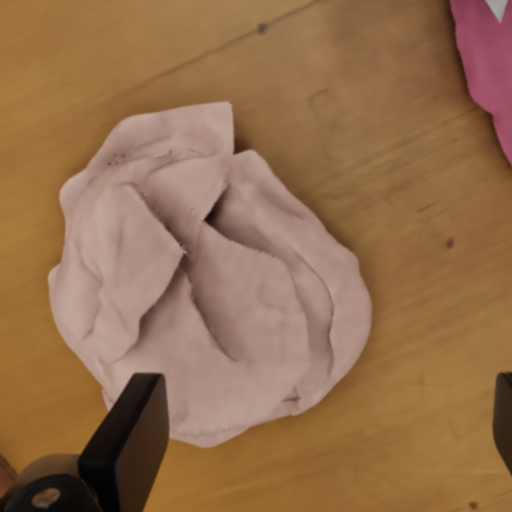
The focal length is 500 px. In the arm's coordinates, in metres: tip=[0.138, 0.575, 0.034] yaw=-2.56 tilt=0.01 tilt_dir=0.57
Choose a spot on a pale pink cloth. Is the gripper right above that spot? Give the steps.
Pale pink cloth: at (227, 232)
Where the gripper would land: (321, 268)
Gap right in the picture ~ -0.042 m
Gap up in the picture ~ 0.019 m
Picture right, in the arm's axes = (cos(yaw), sin(yaw)) = (cos(-2.56), sin(-2.56)) = (-0.836, -0.549)
Picture up, in the arm's axes = (-sin(yaw), cos(yaw)) = (0.549, -0.836)
Move = gap right * picture right + gap up * picture up = -0.042 * (-0.836, -0.549) + 0.019 * (0.549, -0.836) = (0.046, 0.007) m
Target = tip + move = (0.138, 0.575) + (0.046, 0.007) = (0.184, 0.582) m
Length of the move = sqrt(0.046**2 + 0.007**2) = 0.047 m
Lined up (within 0.02 m)? 0.047 >= 0.02, so no
